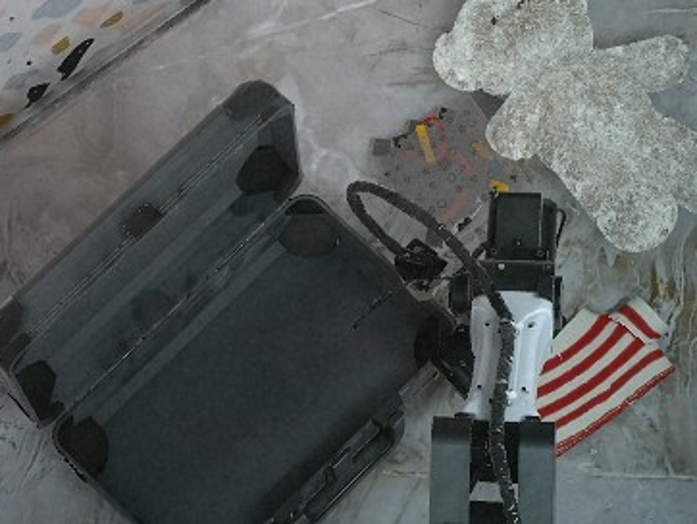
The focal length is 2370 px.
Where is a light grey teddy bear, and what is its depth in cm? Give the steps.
Location: (553, 79)
Edges: (549, 169), (652, 38)
Size in the image = sqrt((652 - 549)^2 + (169 - 38)^2) = 167 px
Actual size: about 16.2 cm
Distance = focal length * actual size / size in the image = 2370 * 16.2 / 167 = 229.9 cm
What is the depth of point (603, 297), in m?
2.222
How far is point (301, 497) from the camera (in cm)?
210.6
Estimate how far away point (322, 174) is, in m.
2.306
